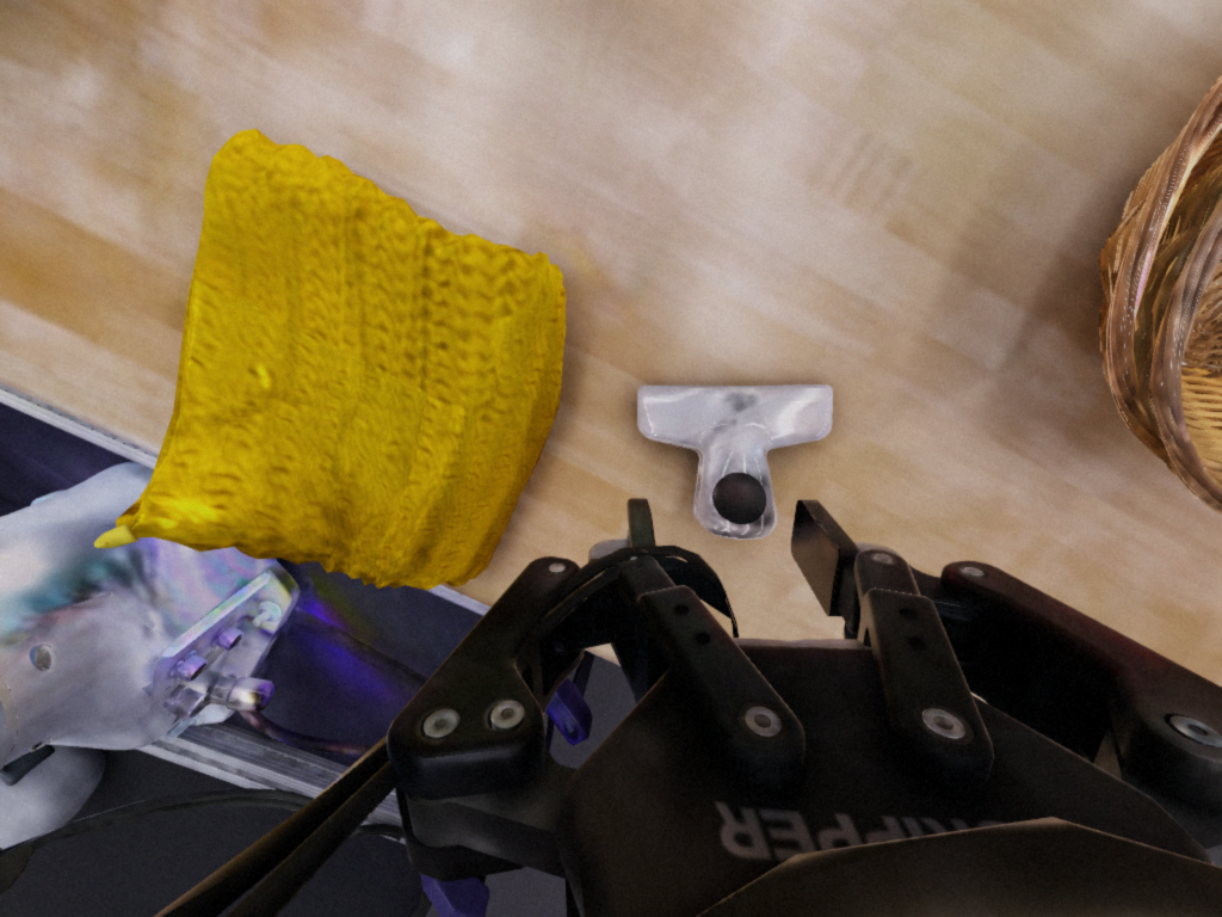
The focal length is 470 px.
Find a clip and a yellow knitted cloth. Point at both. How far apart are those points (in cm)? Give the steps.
Clip: pixel (804, 413), depth ≈ 20.8 cm
Yellow knitted cloth: pixel (374, 451), depth ≈ 19.1 cm
Gap across the image ≈ 18.3 cm
Depth gap = 20.8 - 19.1 = 1.7 cm
Total distance = √(gap across the image² + depth gap²) = √(18.3² + 1.7²) = 18.4 cm
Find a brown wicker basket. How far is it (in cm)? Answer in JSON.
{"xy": [1136, 256], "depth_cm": 13.4}
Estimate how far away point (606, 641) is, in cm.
11.9
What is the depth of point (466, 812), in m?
0.069
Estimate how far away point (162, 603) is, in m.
0.278
